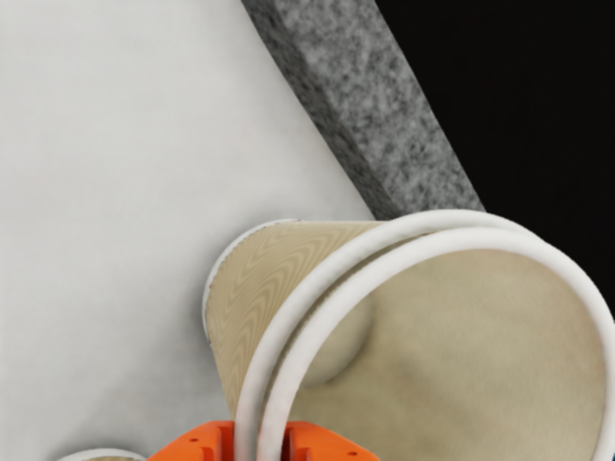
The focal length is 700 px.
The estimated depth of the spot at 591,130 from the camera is 138.4 centimetres.
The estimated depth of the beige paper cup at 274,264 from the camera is 15.9 centimetres.
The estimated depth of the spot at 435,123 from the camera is 22.8 centimetres.
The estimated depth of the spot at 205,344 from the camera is 21.8 centimetres.
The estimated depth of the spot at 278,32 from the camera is 20.0 centimetres.
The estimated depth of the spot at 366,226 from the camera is 15.0 centimetres.
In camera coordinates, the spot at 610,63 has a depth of 138.3 centimetres.
